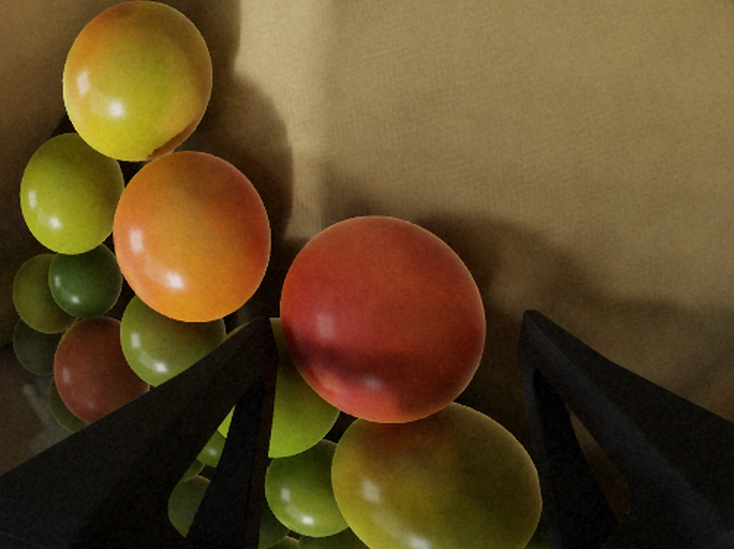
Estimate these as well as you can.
Q1. How far ahead of the fingertips, along the approach axis, is the spot at 41,35? (in cm) Just the number.
A1. 4.6

Q2. Along the gripper's pointing direction, how far is the fingertip plane from the yellow-green tomato located at 115,100? (in cm) Just the number.
A2. 2.2

Q3. Tell me how far the end effector's fingertips are from the orange tomato located at 191,267. (in cm) Just the number.
A3. 5.4

Q4. gripper has to go left to reach the yellow-green tomato located at 115,100? (Y/N)
A4. Y.

Q5. Distance, please: fingertips to the spot at 636,38. (in cm) Just the number.
A5. 9.7

Q6. For alignment with the spot at 277,75, is a left correction of the hand required? (Y/N)
A6. Y.

Q7. Looking at the image, does the spot at 41,35 sit to the right of the end effector? (Y/N)
A7. N.

Q8. How far ahead along the tool axis is the spot at 277,75 from the TCP? (in cm) Just the number.
A8. 5.4

